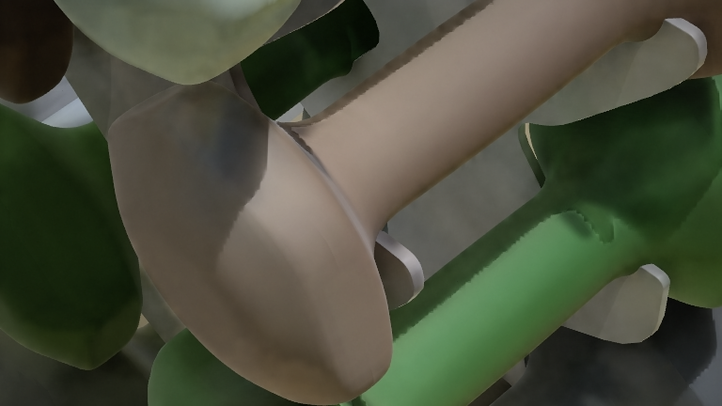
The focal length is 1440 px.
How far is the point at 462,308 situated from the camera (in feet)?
1.181

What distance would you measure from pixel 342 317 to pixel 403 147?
0.143 feet

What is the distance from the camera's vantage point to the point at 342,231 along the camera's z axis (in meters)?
0.255

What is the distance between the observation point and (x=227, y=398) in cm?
31.8

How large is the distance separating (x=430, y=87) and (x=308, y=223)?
0.177ft

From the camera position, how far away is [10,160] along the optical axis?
0.370m

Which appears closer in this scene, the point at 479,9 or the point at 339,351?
the point at 339,351

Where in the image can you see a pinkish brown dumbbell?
(221, 169)

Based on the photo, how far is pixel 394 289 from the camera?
29.5cm

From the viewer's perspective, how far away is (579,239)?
375 mm

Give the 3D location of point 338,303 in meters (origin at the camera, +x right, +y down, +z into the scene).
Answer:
(-0.004, 0.018, 0.260)

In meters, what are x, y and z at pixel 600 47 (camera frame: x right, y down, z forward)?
(0.052, -0.034, 0.316)

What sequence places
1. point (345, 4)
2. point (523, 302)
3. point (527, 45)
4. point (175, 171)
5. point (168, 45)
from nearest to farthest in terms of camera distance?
point (168, 45), point (175, 171), point (527, 45), point (523, 302), point (345, 4)

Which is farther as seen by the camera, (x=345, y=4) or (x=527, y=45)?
(x=345, y=4)

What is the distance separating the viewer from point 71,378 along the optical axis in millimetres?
437

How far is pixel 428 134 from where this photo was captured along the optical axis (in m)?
0.291

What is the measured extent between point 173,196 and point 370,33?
188 millimetres

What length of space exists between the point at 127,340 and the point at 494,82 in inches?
6.44
